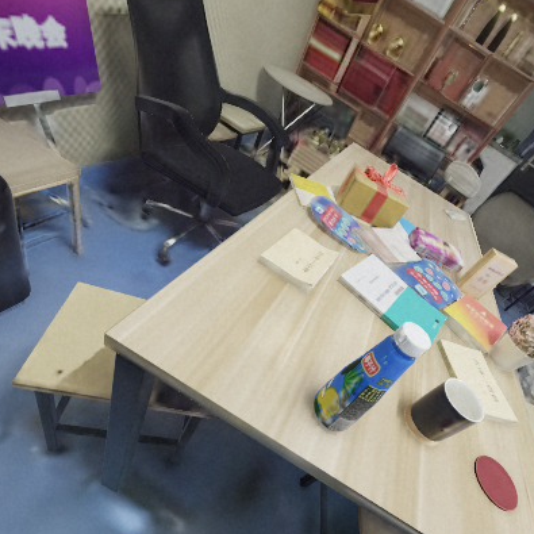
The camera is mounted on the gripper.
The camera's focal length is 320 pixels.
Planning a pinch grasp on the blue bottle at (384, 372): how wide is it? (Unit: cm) roughly 6.6 centimeters
